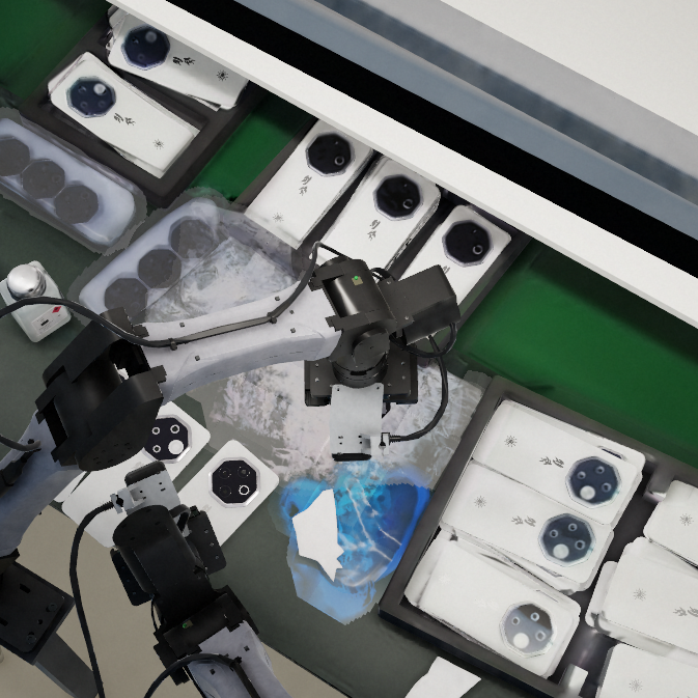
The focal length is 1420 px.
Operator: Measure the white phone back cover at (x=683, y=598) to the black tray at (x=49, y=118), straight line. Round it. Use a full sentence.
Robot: A string stretched from the white phone back cover at (x=683, y=598) to the black tray at (x=49, y=118) would measure 0.9 m.
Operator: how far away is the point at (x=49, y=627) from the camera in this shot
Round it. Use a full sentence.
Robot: The distance from the camera to the point at (x=49, y=627) is 1.5 m.
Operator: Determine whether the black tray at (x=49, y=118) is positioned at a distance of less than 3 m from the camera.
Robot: Yes.
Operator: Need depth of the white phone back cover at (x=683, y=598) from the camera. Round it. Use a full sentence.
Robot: The depth of the white phone back cover at (x=683, y=598) is 1.5 m.
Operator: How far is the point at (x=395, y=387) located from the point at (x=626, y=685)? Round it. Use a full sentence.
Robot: The actual distance between the point at (x=395, y=387) and the point at (x=626, y=685) is close to 0.4 m.
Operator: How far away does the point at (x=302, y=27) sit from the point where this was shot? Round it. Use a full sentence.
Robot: Looking through the camera, the point at (x=302, y=27) is about 0.8 m away.
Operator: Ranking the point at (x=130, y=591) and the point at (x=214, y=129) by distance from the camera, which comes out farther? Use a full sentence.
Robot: Seen from the camera, of the point at (x=130, y=591) and the point at (x=214, y=129) the further one is the point at (x=214, y=129).
